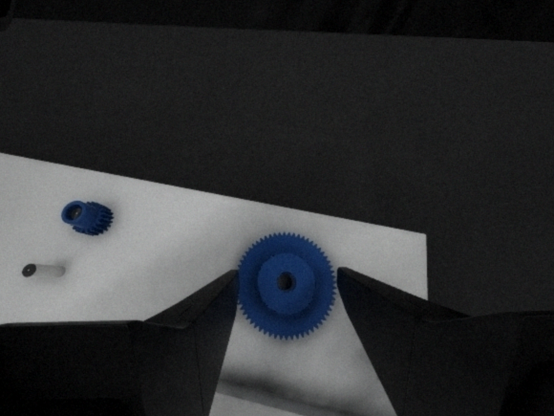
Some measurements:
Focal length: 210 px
Give the depth of the large blue gear at 317,278 relative to the camera.
Answer: 0.13 meters.
Find the real distance, not the image one, between the small blue gear at 87,224 and the large blue gear at 317,278.
Answer: 0.15 meters.
What's the distance to point 55,330 from the camera position?
Answer: 0.03 meters.
Let me know the depth of point 97,165.
Answer: 0.17 meters.
